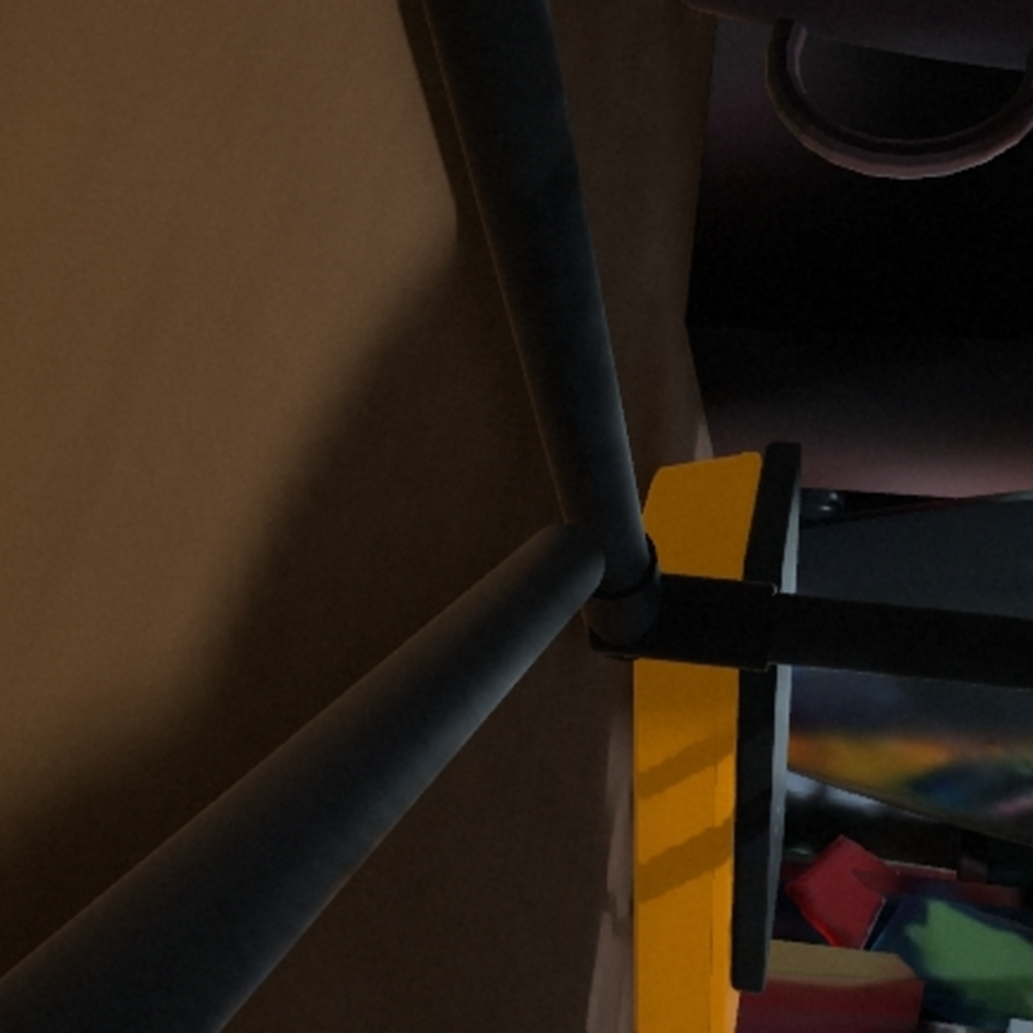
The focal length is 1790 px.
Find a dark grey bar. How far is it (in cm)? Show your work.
Pixel: (316, 811)
Opposite edges: (253, 770), (345, 882)
Size in pixels = √((345 − 253)² + (882 − 770)²) = 145 px
True size ≈ 1.3 cm
Distance from the camera = focal length × true size ÷ size in pixels = 1790 × 1.3 ÷ 145 = 16.0 cm
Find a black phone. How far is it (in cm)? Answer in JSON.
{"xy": [759, 890], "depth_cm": 47.9}
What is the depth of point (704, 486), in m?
0.455
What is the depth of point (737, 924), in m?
0.487
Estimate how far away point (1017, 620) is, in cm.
34.9
